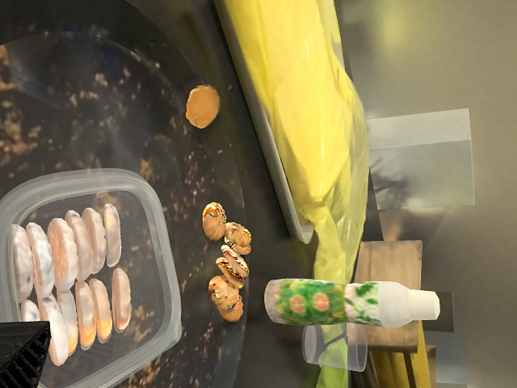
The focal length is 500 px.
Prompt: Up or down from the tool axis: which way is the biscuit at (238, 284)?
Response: down

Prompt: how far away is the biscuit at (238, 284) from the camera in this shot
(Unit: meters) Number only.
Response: 0.496

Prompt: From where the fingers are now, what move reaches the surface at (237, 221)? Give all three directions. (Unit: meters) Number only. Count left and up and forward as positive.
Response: [-0.044, -0.077, 0.355]

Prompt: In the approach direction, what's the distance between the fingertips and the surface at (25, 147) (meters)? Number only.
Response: 0.110

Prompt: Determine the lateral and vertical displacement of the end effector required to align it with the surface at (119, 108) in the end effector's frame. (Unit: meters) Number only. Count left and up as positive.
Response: [0.032, 0.034]

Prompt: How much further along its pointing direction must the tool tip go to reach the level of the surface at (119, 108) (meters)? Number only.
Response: 0.199

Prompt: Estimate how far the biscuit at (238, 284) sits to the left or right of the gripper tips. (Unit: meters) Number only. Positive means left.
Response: -0.050

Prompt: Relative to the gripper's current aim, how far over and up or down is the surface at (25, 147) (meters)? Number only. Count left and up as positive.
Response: [0.060, 0.005]

